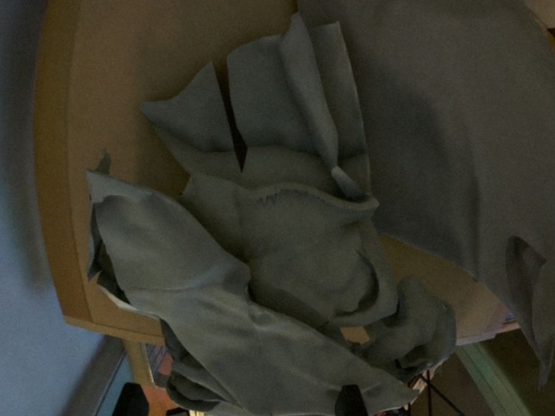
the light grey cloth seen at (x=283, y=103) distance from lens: 15.4 centimetres
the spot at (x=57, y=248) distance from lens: 19.9 centimetres
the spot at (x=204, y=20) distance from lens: 16.3 centimetres
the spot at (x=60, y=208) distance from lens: 19.0 centimetres
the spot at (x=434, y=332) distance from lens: 13.8 centimetres
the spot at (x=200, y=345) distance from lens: 13.6 centimetres
